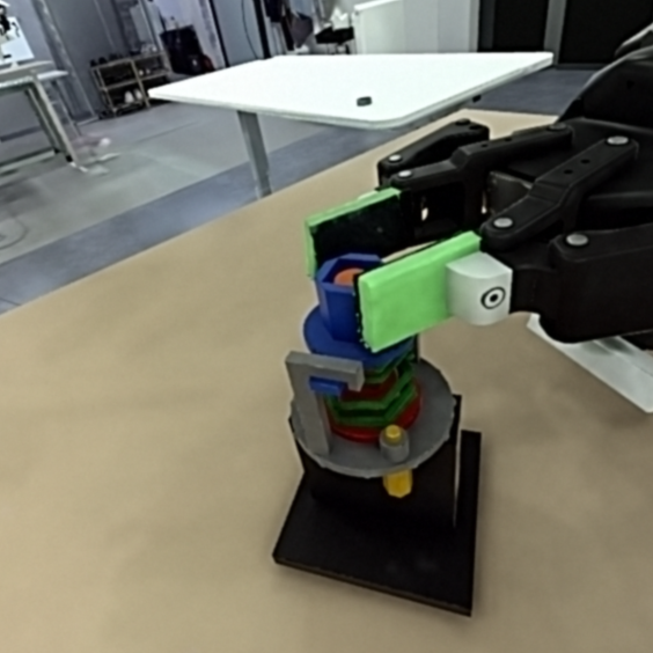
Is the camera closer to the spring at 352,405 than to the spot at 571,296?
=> no
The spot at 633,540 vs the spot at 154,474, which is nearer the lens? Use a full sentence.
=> When the spot at 633,540 and the spot at 154,474 are compared by distance to the camera, the closer is the spot at 633,540.
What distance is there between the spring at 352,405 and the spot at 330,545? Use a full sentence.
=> The actual distance between the spring at 352,405 and the spot at 330,545 is close to 0.080 m.
